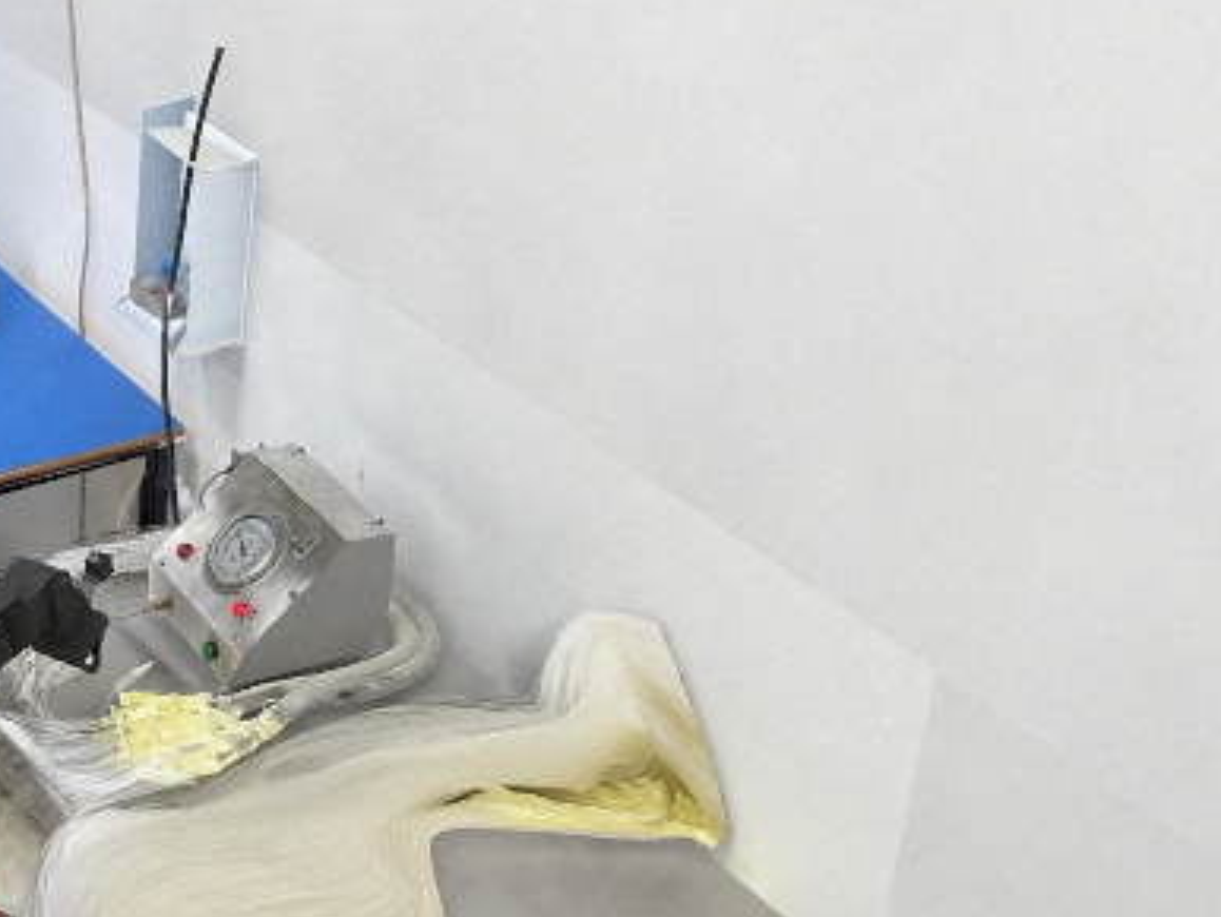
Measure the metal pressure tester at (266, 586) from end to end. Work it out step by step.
Physical size ≈ 29.0 cm
Edges: (202, 657), (352, 493)
Size in pixels = sqrt((352 - 202)^2 + (657 - 493)^2) = 222 px
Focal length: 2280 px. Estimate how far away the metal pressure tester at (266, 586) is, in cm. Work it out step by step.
Distance from the camera = focal length * physical size / size in pixels = 2280 * 29.0 / 222 = 297.8 cm
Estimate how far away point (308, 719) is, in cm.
288.4
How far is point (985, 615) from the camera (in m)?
2.189
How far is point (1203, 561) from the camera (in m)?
1.946
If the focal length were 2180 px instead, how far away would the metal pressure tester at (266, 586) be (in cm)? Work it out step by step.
Distance from the camera = focal length * physical size / size in pixels = 2180 * 29.0 / 222 = 284.8 cm
